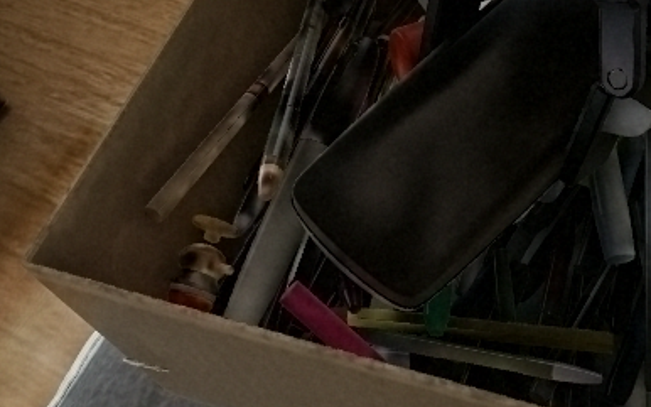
Operator: Could you tell me how far apart point x=555, y=367 and the black case @ x=380, y=200 really are?
(A) 3.2 in
(B) 1.5 in
(C) 2.2 in
(D) 1.0 in
Robot: A
Operator: Estimate the camera's range to the black case @ x=380, y=200.
(A) 8.4 in
(B) 13.1 in
Robot: A
Operator: Is it point x=387, y=277 or point x=113, y=162 that's closer to the camera?
(A) point x=387, y=277
(B) point x=113, y=162
Robot: A
Operator: What is the distance between the camera and point x=203, y=282?
(A) 5.2 in
(B) 2.5 in
(C) 10.5 in
(D) 1.2 in
Robot: C
Operator: Point x=51, y=272 is how far from the camera?
(A) 2.5 in
(B) 4.5 in
(C) 14.7 in
(D) 8.1 in
Robot: D
Operator: How far off is point x=123, y=306 from whoever took this picture?
(A) 8.1 in
(B) 4.4 in
Robot: A
Operator: What's the spatial distance between point x=203, y=282 and point x=113, y=162?
(A) 2.2 in
(B) 0.7 in
(C) 1.3 in
Robot: A
Operator: How far off is point x=555, y=367 from whoever took this picture?
(A) 4.1 in
(B) 9.0 in
(C) 2.7 in
(D) 6.0 in
Robot: B
